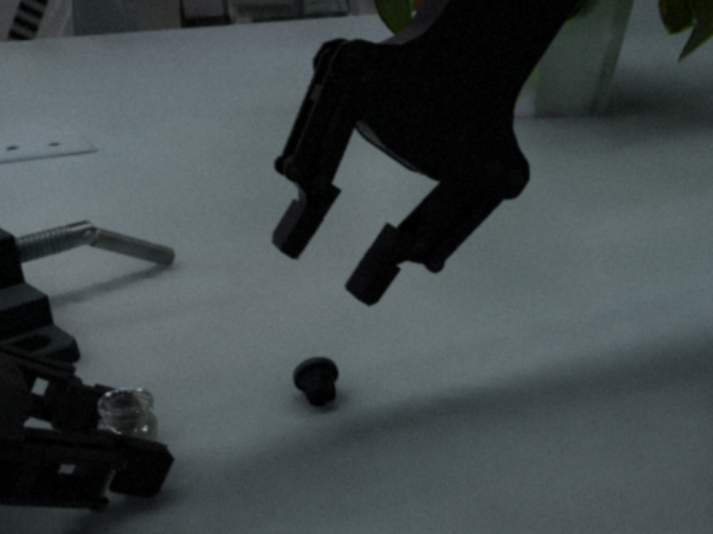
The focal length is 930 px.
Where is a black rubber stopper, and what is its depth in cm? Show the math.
Location: (320, 390)
Endpoints: (315, 357), (315, 406)
Apparent span = 406 - 357 = 49 px
True span: about 2.0 cm
Depth = focal length * true span / apparent span = 930 * 2.0 / 49 = 38.0 cm
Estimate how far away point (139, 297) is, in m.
0.48
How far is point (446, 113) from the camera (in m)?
0.34
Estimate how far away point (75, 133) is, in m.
0.80
